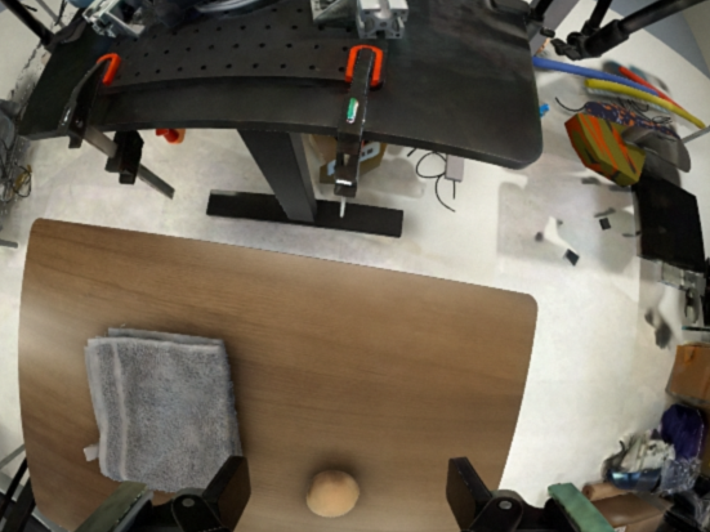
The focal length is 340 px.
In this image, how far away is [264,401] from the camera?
305 millimetres

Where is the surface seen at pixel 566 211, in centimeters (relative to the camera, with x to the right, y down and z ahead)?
(77.6, -20.5, 108.6)

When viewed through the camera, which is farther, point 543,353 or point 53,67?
point 543,353

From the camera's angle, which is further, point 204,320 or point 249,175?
point 249,175

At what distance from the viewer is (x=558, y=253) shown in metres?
1.069

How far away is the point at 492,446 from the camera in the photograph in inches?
12.28

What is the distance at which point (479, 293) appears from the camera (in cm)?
32.6

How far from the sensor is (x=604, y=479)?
996 millimetres

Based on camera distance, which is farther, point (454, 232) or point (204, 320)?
point (454, 232)

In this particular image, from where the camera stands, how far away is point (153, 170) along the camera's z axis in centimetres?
103.1

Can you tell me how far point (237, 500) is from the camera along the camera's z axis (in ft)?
0.350

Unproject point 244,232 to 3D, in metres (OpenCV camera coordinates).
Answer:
(-0.344, -0.106, 1.026)

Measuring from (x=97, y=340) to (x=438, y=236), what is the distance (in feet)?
3.124

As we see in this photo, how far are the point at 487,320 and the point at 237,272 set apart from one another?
251 millimetres

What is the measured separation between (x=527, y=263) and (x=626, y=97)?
113.2 centimetres

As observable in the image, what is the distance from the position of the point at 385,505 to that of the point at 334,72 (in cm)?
42.1

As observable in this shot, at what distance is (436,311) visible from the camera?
322 millimetres

